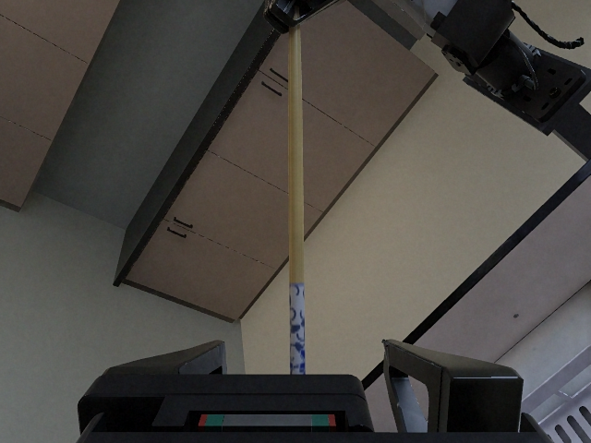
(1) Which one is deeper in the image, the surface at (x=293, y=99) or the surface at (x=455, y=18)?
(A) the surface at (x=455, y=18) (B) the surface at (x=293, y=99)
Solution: A
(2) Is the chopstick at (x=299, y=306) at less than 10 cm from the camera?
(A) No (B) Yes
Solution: A
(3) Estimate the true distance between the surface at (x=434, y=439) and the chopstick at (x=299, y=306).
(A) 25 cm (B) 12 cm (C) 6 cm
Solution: B
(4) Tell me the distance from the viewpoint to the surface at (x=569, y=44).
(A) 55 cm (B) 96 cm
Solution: A
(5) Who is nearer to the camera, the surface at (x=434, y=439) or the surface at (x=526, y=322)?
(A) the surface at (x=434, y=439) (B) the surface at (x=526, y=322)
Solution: A
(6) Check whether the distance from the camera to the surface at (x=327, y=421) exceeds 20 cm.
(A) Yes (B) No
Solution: B
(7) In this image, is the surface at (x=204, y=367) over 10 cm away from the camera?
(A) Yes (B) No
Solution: A
